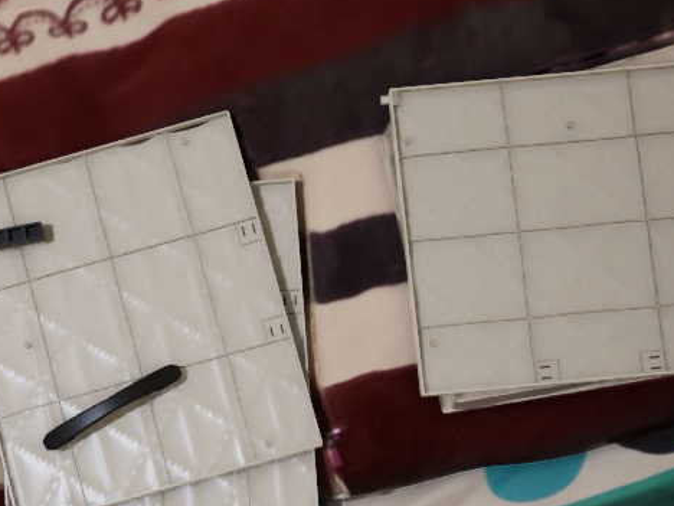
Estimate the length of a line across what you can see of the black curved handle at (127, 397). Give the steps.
Real span ~ 11.9 cm
Opposite edges: (44, 444), (178, 369)
Apparent span = sqrt((178 - 44)**2 + (444 - 369)**2) = 154 px
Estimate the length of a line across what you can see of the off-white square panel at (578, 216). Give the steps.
Real span ~ 24.6 cm
Opposite edges: (565, 72), (593, 381)
Apparent span = sqrt((593 - 565)**2 + (381 - 72)**2) = 310 px
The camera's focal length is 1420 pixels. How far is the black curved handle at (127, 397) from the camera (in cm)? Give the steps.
Distance from the camera = focal length * real span / apparent span = 1420 * 11.9 / 154 = 109.7 cm
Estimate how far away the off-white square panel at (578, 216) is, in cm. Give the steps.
Distance from the camera = focal length * real span / apparent span = 1420 * 24.6 / 310 = 112.7 cm
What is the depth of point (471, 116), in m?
1.117
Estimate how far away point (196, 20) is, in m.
1.147
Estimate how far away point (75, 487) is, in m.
1.102
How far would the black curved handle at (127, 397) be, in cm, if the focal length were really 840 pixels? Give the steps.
Distance from the camera = focal length * real span / apparent span = 840 * 11.9 / 154 = 64.9 cm
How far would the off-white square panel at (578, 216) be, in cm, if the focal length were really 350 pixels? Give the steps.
Distance from the camera = focal length * real span / apparent span = 350 * 24.6 / 310 = 27.8 cm
